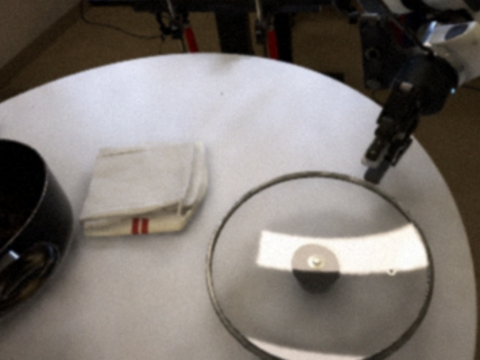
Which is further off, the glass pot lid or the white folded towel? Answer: white folded towel
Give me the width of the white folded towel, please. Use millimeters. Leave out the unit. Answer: 172
